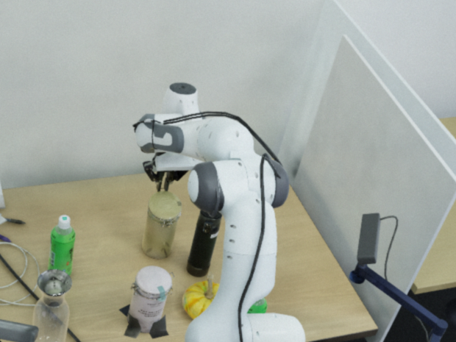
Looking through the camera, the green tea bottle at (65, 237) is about 2.33 meters away.
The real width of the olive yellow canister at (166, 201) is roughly 0.09 meters.
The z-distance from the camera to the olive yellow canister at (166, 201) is 2.45 meters.
